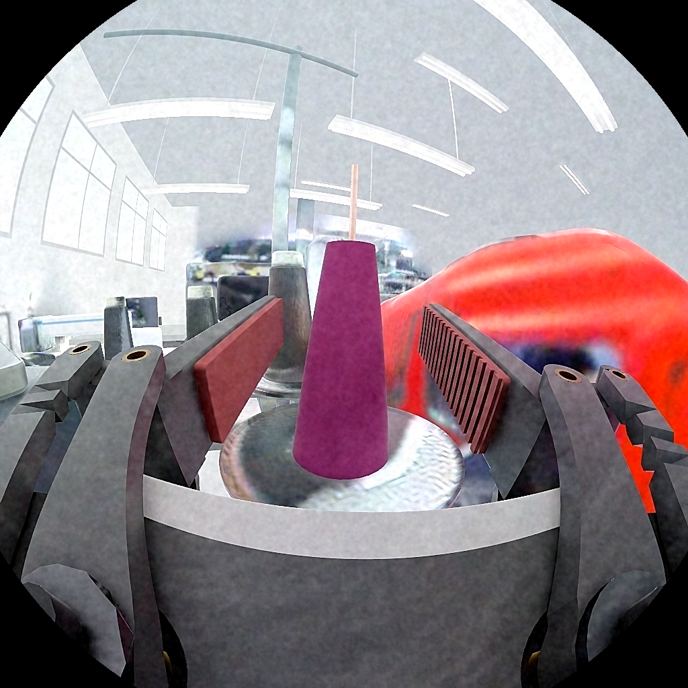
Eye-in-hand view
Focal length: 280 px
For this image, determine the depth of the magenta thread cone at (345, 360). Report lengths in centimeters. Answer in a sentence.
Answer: The magenta thread cone at (345, 360) has a depth from the camera of 10.9 centimetres.
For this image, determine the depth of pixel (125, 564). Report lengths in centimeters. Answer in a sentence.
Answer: Pixel (125, 564) has a depth from the camera of 1.0 centimetres.
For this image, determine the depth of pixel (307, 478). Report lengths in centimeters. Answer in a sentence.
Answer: Pixel (307, 478) has a depth from the camera of 11.3 centimetres.
